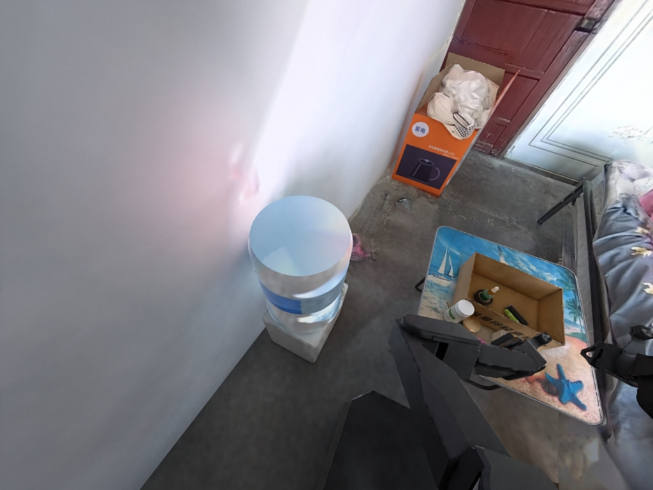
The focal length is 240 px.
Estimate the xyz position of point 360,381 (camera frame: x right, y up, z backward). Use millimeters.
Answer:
(157, -628, -1123)

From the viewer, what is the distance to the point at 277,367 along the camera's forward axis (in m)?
1.14

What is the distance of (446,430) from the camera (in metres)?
0.32

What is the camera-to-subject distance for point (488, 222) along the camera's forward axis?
173.3 centimetres

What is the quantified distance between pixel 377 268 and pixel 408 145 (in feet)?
2.93

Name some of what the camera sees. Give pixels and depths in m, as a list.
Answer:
- orange carton (444, 123): 1.454 m
- big water bottle (312, 266): 0.557 m

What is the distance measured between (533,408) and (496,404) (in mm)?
169

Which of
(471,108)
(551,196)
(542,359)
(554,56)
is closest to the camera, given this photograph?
(542,359)

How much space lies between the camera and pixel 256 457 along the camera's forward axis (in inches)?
37.55

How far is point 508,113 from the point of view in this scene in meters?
1.89

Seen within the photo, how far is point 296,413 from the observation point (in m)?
1.04

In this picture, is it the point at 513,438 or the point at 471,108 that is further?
the point at 471,108

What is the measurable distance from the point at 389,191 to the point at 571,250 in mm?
1263

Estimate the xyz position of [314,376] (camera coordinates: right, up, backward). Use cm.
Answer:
(-5.4, -60.3, -112.5)

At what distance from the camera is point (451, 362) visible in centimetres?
53.4

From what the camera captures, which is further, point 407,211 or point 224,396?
point 407,211

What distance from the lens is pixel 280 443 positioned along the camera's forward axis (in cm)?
98.2

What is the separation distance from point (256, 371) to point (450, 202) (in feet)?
5.55
